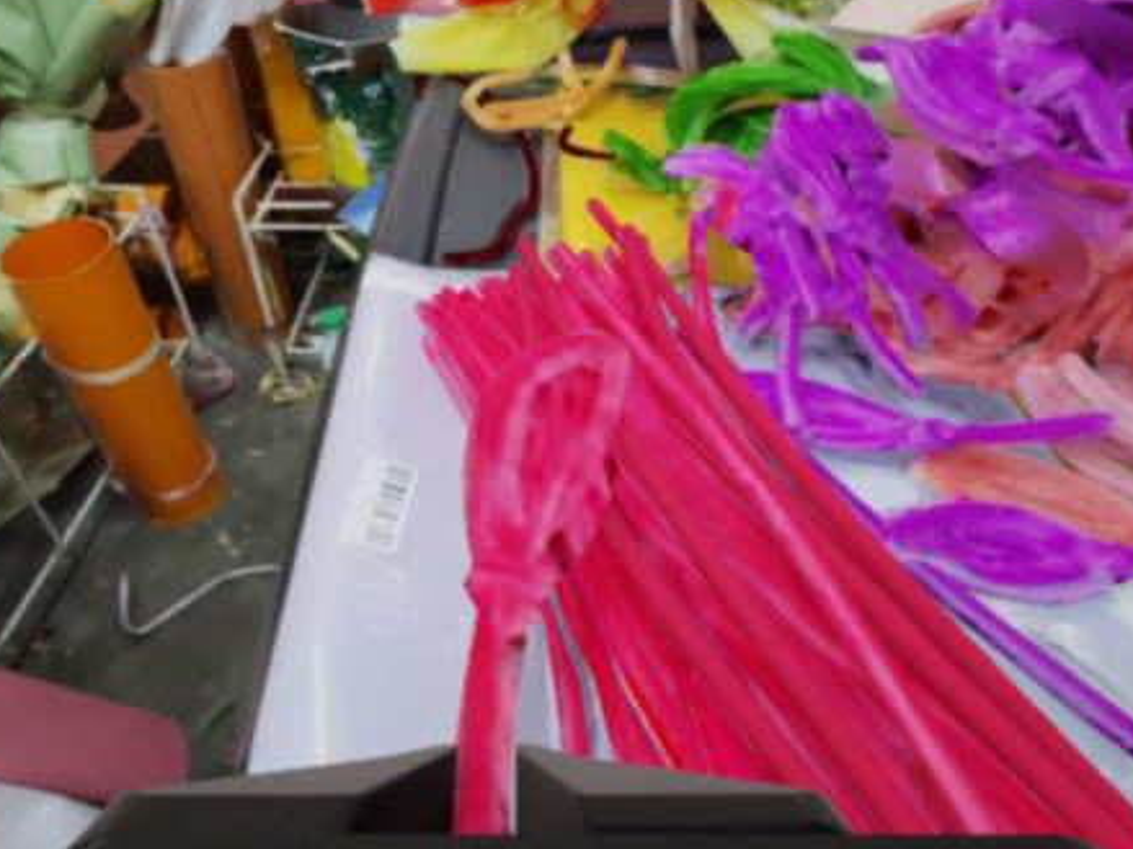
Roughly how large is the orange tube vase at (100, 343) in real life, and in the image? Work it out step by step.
True span ~ 36.1 cm
Opposite edges: (43, 224), (188, 523)
Apparent span = sqrt((188 - 43)**2 + (523 - 224)**2) = 332 px
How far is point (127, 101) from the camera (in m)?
1.225
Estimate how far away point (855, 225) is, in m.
0.314
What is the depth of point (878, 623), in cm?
19.8
